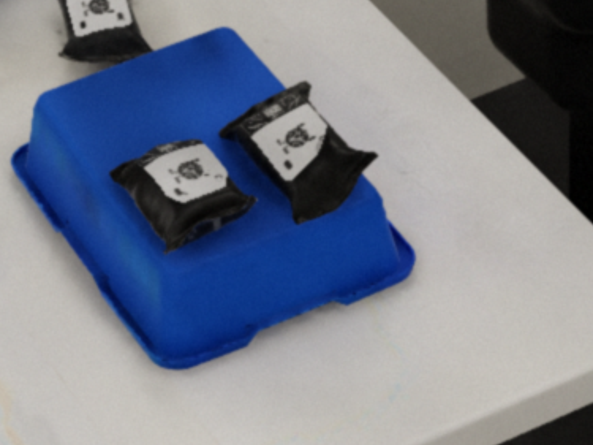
(1) I want to know how far the black packet located at x=294, y=138 is from the camera. Answer in meters.
Solution: 2.06 meters
(2) How far does the camera sit from the surface at x=489, y=358? Answer in meters.
Solution: 2.03 meters
(3) In three-dimensional space, how far apart are the surface at x=478, y=187 and the black packet located at x=294, y=138? Answer in meters.
Solution: 0.20 meters
